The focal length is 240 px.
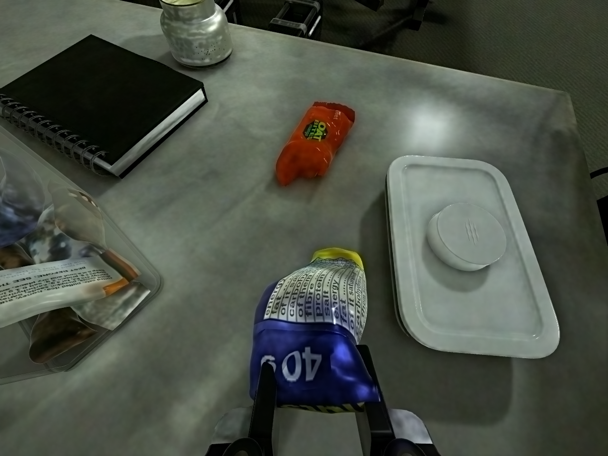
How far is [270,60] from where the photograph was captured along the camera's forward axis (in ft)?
1.061

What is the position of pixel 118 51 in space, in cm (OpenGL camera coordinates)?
(-22.4, 21.4, -28.8)

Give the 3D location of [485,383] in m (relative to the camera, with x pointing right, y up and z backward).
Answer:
(0.131, -0.112, -0.172)

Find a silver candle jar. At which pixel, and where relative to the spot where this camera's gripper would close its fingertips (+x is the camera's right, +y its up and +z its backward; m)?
(181, 23), offset (-0.145, 0.292, -0.160)

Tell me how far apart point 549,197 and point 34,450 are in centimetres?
46.1

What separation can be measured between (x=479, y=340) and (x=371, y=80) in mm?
309

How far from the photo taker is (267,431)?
0.243 ft

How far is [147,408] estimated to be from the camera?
16.1 cm

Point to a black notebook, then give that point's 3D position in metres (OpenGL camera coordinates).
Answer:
(63, 102), at (-0.252, 0.132, -0.250)

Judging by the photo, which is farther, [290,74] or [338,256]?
[290,74]

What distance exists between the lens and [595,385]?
0.568 ft

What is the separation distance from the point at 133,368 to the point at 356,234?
0.200 meters

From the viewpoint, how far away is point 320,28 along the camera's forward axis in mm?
1026

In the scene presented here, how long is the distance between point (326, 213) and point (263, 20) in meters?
1.405

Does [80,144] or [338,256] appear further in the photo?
[80,144]

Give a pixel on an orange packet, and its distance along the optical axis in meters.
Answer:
(318, 126), 0.242 meters

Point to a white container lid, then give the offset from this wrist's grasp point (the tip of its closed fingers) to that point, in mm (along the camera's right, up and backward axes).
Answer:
[445,213], offset (102, 71, -69)

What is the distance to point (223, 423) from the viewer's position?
78 mm

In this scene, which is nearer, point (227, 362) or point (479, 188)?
point (227, 362)

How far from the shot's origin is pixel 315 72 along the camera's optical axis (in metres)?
0.315

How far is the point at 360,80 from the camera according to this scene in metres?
0.310

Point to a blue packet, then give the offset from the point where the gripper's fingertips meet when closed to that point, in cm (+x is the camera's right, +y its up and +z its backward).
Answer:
[305,336], offset (-0.5, 1.4, 1.0)
